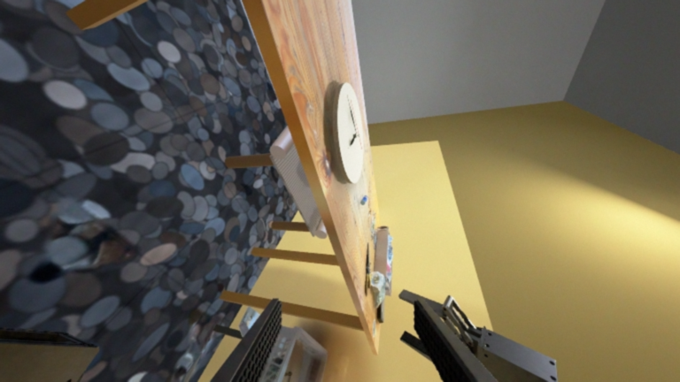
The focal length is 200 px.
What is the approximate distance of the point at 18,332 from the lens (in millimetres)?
446

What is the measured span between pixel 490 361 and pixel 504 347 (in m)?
0.028

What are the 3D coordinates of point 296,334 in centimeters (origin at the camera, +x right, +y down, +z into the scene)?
(-14.8, 48.6, 67.1)

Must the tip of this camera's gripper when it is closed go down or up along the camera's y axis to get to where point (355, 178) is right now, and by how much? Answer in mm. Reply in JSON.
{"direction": "up", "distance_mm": 117}

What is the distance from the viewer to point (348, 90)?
0.396 metres

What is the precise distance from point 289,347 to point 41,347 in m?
0.535

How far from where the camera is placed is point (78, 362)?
0.441 meters

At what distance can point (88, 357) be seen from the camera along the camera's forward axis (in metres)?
0.455

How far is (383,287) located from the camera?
0.756 meters

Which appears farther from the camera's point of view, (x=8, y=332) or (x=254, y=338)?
(x=8, y=332)

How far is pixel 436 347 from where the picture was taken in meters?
0.107

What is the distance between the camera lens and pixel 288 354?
0.632 meters

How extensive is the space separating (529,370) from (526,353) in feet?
0.083

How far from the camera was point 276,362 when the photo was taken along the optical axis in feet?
2.061

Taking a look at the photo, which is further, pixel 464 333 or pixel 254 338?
pixel 464 333

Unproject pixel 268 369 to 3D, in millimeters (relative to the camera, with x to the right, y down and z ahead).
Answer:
(-222, 557, 619)

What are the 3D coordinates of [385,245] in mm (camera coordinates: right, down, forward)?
(188, 225, 820)

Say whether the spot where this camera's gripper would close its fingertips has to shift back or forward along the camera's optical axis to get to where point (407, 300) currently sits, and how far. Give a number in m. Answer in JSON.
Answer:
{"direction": "forward", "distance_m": 0.215}

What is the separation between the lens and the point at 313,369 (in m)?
0.889

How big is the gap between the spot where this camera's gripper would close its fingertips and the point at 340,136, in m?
0.261

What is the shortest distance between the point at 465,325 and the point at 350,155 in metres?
0.360

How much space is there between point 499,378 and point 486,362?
2.2 centimetres

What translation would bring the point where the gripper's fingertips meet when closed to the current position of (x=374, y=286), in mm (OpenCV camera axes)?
(119, 252, 551)

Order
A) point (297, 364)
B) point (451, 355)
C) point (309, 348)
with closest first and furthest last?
point (451, 355)
point (297, 364)
point (309, 348)

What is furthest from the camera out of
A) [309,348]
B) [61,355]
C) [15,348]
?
[309,348]

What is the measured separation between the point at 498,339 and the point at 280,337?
0.646m

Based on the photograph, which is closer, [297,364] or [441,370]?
[441,370]
